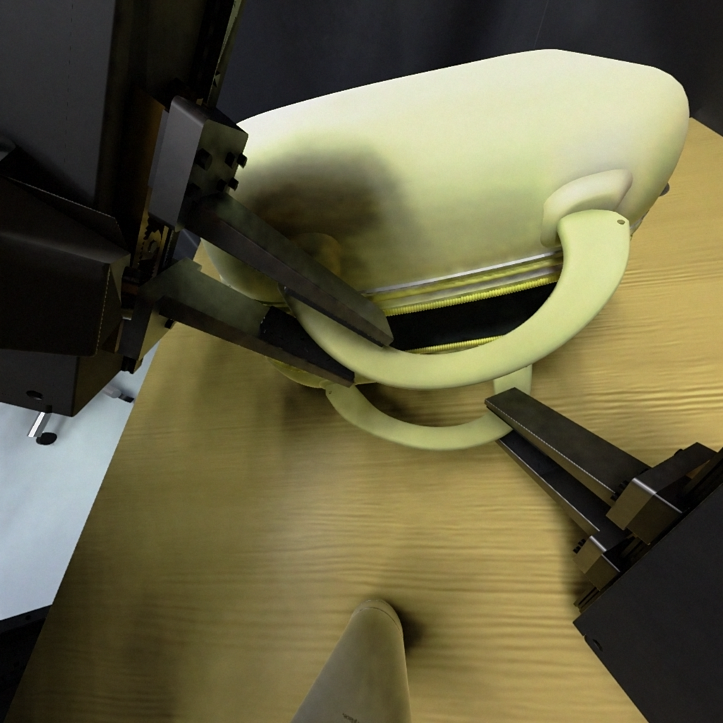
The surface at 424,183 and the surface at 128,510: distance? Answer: 34.6 cm
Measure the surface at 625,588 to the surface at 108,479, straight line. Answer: 38.7 cm
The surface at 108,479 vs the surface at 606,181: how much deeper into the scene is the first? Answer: 14.0 cm
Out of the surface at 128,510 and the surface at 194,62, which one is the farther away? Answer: the surface at 128,510
